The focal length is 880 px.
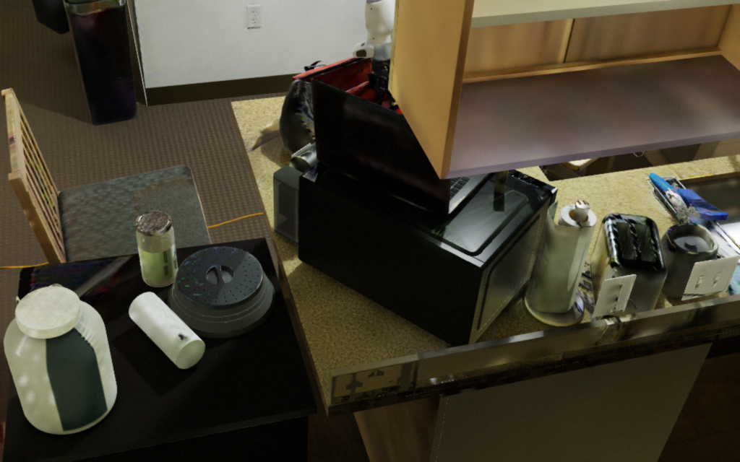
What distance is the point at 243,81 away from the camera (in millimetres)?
4391

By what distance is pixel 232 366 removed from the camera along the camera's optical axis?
2.043 meters

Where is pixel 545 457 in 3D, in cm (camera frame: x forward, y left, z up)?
(235.3, -46.8, -60.3)

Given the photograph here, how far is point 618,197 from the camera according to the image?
258.5 cm

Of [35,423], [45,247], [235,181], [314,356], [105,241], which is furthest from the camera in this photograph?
[235,181]

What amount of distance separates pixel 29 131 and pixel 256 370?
1104 mm

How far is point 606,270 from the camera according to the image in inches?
84.61

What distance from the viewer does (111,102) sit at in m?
4.130

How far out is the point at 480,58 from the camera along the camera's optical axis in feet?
6.018

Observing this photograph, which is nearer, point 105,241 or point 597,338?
point 597,338

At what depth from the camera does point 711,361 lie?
10.758 feet

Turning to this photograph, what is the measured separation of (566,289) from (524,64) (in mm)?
571

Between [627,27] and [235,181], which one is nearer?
[627,27]

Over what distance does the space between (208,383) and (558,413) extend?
878 millimetres

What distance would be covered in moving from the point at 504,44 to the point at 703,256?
807 mm

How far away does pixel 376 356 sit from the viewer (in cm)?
206.7

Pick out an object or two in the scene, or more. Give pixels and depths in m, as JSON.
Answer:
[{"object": "paper towel roll", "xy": [564, 240], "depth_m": 2.023}, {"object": "protein powder tub", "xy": [82, 381], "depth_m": 1.787}, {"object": "round microwave cover", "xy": [212, 321], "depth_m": 2.091}]

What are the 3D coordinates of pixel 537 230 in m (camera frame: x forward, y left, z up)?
(2.109, -0.399, 0.001)
